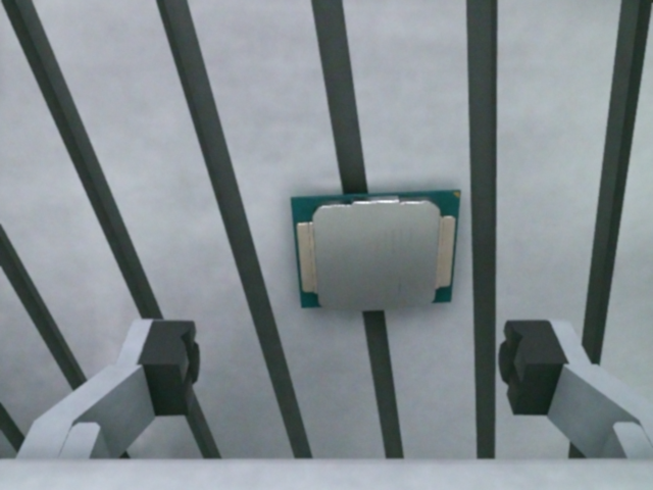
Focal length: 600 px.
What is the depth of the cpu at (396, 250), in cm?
19.9
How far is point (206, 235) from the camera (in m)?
0.199
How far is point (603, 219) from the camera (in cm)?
20.4
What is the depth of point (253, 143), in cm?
18.0
